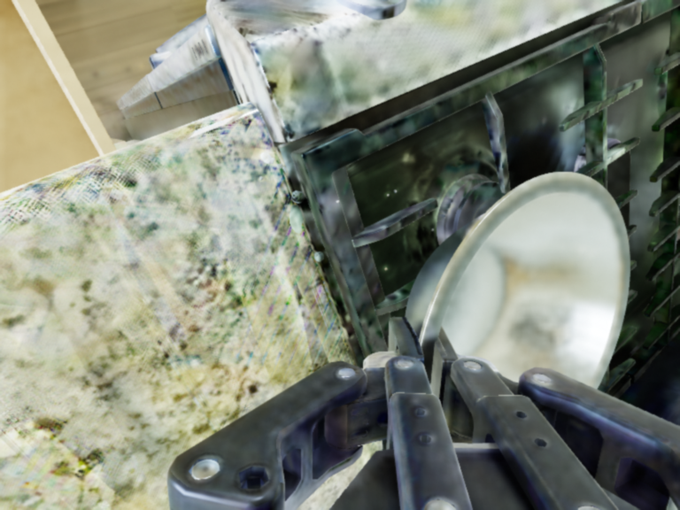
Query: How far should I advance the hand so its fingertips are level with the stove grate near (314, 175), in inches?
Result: About 3.8 inches
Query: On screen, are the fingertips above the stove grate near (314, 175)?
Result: No
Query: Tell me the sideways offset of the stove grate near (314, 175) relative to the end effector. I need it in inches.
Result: Left: 1.8 inches
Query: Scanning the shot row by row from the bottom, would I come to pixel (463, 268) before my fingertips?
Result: No
